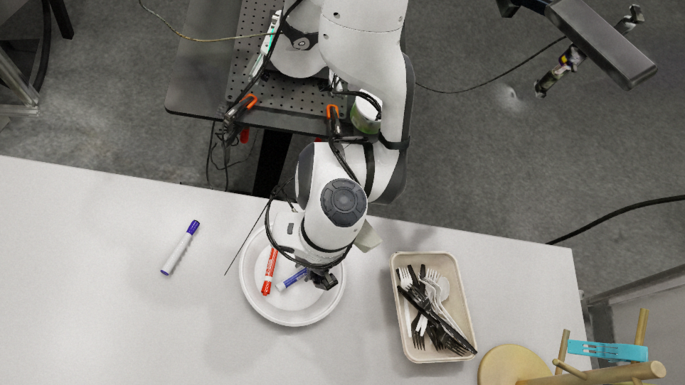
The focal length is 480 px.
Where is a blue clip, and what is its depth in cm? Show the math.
Pixel: (622, 350)
Endpoints: (567, 349), (647, 355)
Apparent size = √((647 - 567)² + (355 - 349)²) = 80 px
Actual size ≈ 11.9 cm
Distance from the camera = focal length · actual size / apparent size = 480 · 11.9 / 80 = 71.4 cm
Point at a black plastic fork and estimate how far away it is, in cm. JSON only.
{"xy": [444, 335], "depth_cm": 97.8}
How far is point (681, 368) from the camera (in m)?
1.414
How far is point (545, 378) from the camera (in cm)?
88.5
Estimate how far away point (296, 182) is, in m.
0.797
